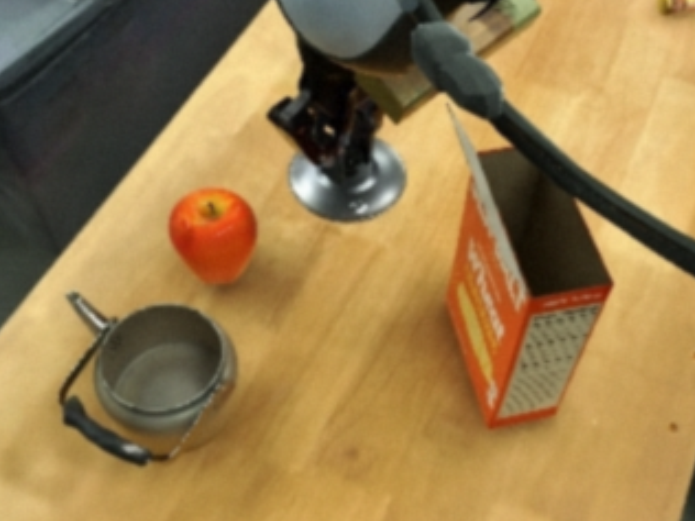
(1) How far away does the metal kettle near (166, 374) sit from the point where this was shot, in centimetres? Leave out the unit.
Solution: 77.8
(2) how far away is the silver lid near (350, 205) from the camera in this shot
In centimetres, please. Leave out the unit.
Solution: 70.9
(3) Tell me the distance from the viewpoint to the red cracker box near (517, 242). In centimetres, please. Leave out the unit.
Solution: 77.4
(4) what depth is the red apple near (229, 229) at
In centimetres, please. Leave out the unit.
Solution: 77.2
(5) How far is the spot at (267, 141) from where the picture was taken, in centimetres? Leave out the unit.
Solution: 94.0
